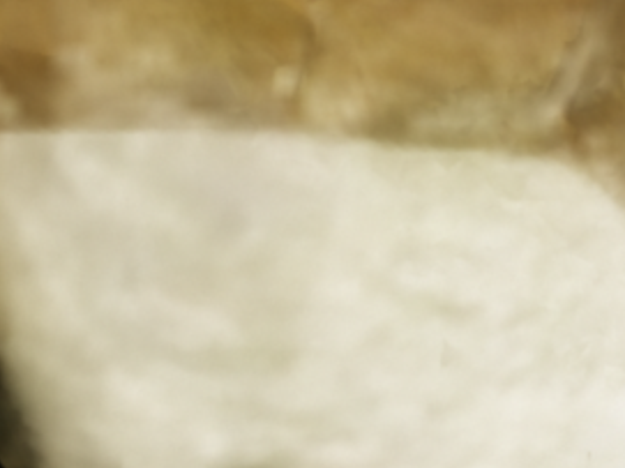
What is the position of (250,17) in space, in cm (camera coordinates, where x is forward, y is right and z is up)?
(13.8, -0.5, 1.6)

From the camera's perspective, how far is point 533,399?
5.46 inches

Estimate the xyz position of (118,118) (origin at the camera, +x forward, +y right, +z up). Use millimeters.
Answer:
(133, -14, 8)

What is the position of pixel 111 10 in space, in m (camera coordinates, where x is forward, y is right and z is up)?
(0.136, -0.015, 0.016)

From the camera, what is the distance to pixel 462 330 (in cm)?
13.6

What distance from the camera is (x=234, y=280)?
0.134 meters

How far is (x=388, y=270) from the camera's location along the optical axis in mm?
135

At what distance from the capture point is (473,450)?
0.450 feet

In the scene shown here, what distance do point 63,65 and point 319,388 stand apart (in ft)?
0.098

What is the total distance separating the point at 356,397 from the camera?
0.134 meters

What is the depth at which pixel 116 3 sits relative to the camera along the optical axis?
13.6 cm

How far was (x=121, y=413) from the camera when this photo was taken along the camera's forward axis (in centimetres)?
13.3

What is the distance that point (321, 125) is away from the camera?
5.34 inches
